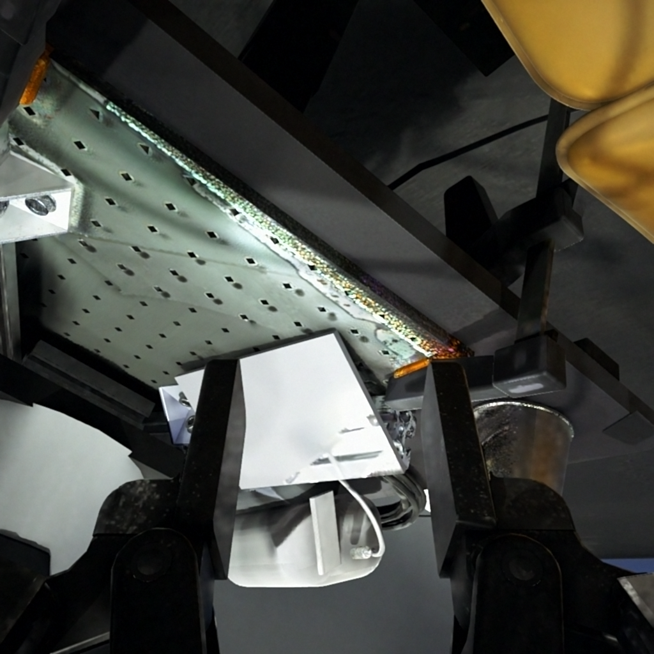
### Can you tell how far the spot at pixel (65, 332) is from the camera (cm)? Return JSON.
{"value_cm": 45.5}

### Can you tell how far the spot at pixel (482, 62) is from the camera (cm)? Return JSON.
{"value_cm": 90.6}

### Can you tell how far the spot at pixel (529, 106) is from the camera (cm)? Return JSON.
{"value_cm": 104.1}

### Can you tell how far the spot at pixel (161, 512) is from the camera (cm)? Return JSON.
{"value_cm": 9.6}

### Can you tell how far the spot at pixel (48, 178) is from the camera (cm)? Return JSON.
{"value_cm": 30.8}

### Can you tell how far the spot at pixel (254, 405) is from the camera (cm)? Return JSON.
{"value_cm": 41.6}

